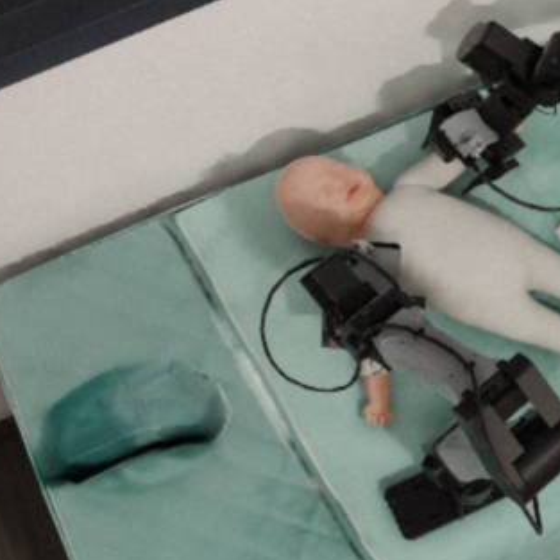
The spot at pixel (491, 15) sits 209 centimetres from the camera.
The spot at pixel (491, 15) lies at a distance from the baby doll near (478, 246) of about 35 centimetres.
In this image, the depth of the spot at pixel (84, 13) is roughly 171 centimetres.
In camera coordinates, the baby doll near (478, 246) has a depth of 194 centimetres.
Looking through the camera, the spot at pixel (36, 206) is about 202 centimetres away.
From the lens, the spot at pixel (18, 263) is about 214 centimetres away.
Taking depth into account, the spot at pixel (18, 263) and the spot at pixel (36, 206) are 15 centimetres apart.
